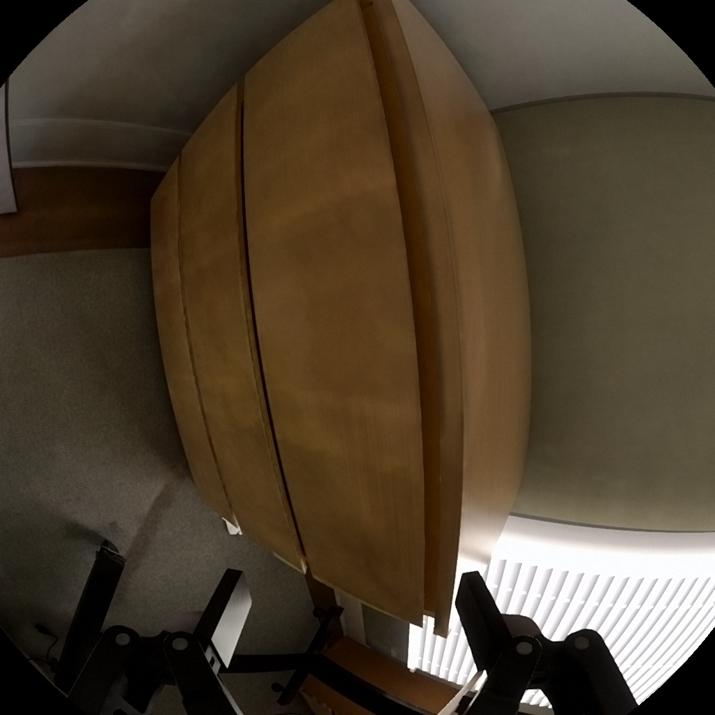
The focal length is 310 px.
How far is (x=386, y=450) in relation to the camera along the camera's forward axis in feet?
0.890

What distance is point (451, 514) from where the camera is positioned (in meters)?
0.236

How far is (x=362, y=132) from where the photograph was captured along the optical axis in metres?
0.218

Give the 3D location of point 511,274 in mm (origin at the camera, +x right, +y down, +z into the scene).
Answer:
(221, -119, 395)

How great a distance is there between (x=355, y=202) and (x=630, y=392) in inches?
25.52

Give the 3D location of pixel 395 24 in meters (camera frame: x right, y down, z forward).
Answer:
(0.035, -0.306, 0.161)

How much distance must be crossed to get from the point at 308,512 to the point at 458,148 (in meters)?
0.459

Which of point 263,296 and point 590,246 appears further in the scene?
point 590,246

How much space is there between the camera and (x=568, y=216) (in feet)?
1.665

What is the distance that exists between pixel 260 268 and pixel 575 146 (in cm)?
71.2

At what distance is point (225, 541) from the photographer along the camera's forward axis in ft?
2.614

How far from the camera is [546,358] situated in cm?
58.9

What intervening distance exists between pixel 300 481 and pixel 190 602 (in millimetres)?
822

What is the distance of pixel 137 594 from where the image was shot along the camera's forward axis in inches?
21.02

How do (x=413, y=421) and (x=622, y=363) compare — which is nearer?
(x=413, y=421)

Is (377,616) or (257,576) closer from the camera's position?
(257,576)

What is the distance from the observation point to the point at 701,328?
1.111 feet
